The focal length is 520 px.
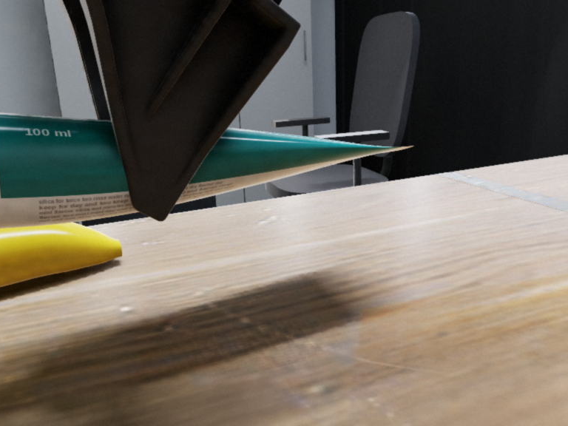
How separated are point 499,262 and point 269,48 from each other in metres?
0.18

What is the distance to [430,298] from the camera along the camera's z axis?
0.24m

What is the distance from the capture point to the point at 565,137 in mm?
1853

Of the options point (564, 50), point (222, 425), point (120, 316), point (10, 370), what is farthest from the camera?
point (564, 50)

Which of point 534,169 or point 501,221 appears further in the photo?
point 534,169

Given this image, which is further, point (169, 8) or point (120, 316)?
point (120, 316)

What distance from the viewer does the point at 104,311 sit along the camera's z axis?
0.24 m

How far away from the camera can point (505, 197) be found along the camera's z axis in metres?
0.40

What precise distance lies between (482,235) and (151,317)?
20.0cm

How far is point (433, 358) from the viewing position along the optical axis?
0.630ft

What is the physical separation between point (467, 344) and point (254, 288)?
10.1 cm

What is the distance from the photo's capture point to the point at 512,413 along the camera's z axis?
0.530 feet

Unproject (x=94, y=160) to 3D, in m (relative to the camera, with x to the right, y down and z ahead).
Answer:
(-0.061, -0.017, 0.166)

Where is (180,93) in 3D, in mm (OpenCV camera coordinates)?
(-34, -39, 170)

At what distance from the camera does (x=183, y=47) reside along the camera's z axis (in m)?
0.16

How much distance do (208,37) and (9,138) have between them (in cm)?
7.0

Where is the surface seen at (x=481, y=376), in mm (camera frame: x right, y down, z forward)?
(67, 56, 180)

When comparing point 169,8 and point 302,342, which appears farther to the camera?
point 302,342

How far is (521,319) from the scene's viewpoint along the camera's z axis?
21.7cm

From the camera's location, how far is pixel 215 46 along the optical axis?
0.17m

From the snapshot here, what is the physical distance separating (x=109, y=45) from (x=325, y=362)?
129 mm

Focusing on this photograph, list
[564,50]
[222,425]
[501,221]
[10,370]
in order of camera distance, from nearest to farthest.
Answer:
1. [222,425]
2. [10,370]
3. [501,221]
4. [564,50]

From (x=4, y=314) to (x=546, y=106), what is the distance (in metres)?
2.01
